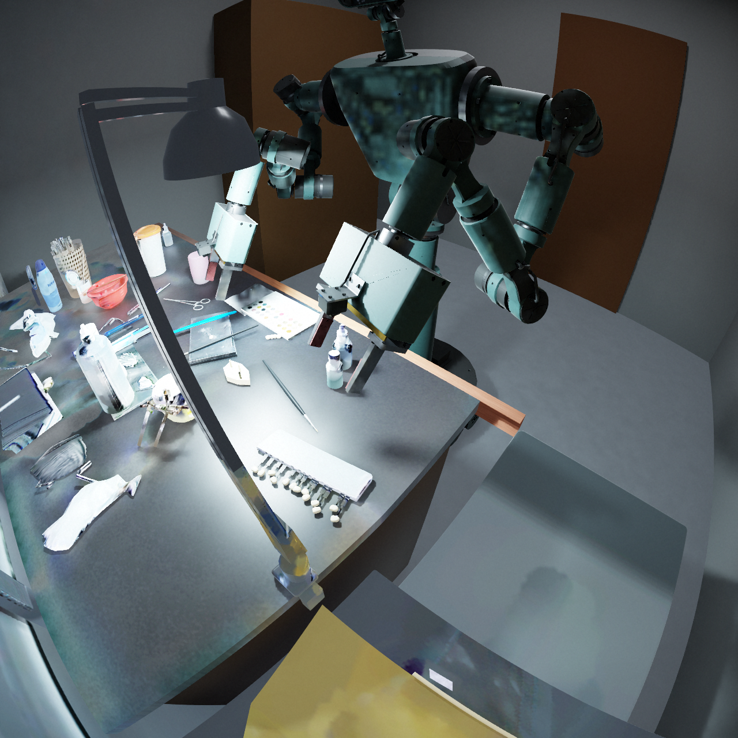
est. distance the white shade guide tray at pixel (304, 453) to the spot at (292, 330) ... 28 centimeters
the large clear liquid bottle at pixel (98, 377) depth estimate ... 45 centimeters
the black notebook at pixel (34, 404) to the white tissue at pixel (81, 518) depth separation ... 11 centimeters
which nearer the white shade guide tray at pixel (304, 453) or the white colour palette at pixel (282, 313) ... the white shade guide tray
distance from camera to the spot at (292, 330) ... 68 centimeters
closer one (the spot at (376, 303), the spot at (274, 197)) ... the spot at (376, 303)
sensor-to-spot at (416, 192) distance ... 34 centimeters
